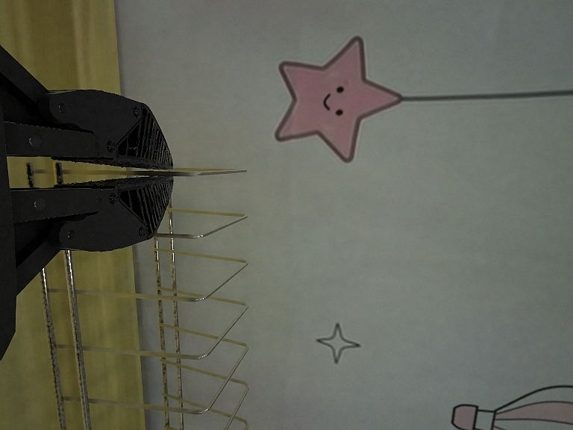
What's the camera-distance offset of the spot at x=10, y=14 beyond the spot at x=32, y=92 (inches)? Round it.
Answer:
Approximately 5 in
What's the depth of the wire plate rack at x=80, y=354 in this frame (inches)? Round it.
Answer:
Approximately 8 in
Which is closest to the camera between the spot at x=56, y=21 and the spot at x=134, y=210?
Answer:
The spot at x=134, y=210
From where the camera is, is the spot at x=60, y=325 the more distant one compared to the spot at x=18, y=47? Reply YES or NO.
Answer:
YES
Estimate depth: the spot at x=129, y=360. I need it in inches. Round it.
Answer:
Approximately 13 in
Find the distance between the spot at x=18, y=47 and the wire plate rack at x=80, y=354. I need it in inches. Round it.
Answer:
Approximately 8 in
